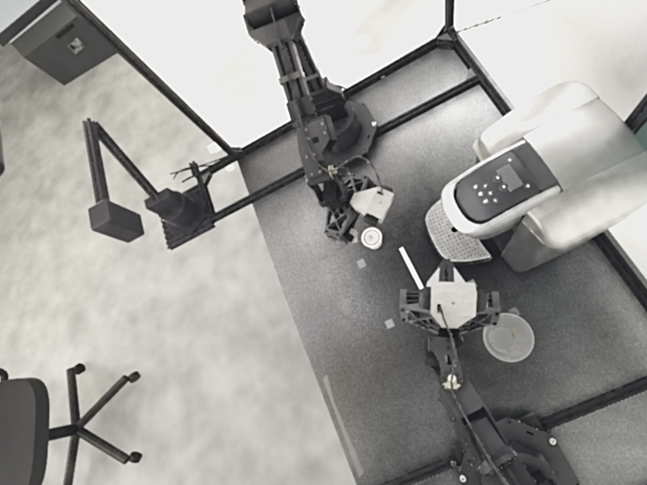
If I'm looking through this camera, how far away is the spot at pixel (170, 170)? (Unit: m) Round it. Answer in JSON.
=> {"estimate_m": 2.26}
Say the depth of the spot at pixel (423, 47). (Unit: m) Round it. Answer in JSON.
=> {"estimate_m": 1.06}
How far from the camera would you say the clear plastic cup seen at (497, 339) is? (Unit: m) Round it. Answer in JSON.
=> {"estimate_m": 0.80}
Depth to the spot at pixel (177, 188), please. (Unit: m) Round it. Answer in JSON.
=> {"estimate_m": 2.21}
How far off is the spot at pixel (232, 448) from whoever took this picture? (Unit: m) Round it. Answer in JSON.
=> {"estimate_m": 1.67}
